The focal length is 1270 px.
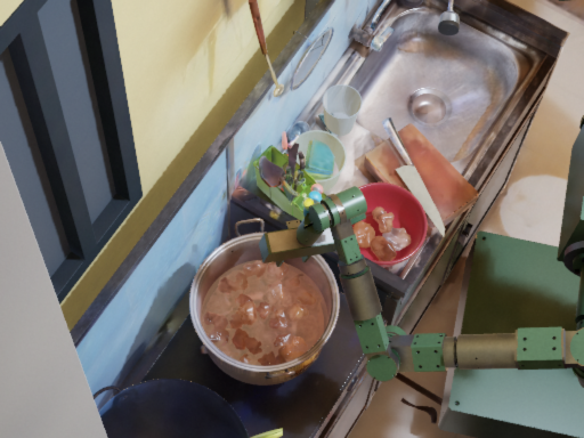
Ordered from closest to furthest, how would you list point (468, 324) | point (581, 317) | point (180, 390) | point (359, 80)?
1. point (581, 317)
2. point (180, 390)
3. point (359, 80)
4. point (468, 324)

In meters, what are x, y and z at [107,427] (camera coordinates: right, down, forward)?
(-0.374, 0.423, 2.579)

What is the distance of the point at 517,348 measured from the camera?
2355 mm

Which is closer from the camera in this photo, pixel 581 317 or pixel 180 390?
pixel 581 317

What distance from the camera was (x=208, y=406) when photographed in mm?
2609

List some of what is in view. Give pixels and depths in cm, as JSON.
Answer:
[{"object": "translucent plastic cup", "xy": [340, 104], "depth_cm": 298.1}, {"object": "large silver pot", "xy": [317, 317], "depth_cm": 267.5}, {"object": "wooden cutting board", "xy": [455, 196], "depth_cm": 284.2}, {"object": "hanging strainer", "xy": [310, 61], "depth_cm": 275.3}, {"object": "chef knife", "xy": [407, 176], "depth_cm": 286.2}]

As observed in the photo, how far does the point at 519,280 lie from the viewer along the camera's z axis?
3371mm

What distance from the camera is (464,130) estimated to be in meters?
3.111

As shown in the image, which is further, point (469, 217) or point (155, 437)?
point (469, 217)

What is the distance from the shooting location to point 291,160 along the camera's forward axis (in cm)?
275.1

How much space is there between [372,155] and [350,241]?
2.019ft

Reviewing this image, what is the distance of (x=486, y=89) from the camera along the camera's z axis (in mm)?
3163

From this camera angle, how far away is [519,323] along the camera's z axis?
10.891 feet

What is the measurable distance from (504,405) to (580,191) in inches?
35.89

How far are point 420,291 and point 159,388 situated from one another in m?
0.718

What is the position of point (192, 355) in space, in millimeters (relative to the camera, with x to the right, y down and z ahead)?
(-215, 294, 2740)

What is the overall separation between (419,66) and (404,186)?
0.454 meters

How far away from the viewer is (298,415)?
8.837 feet
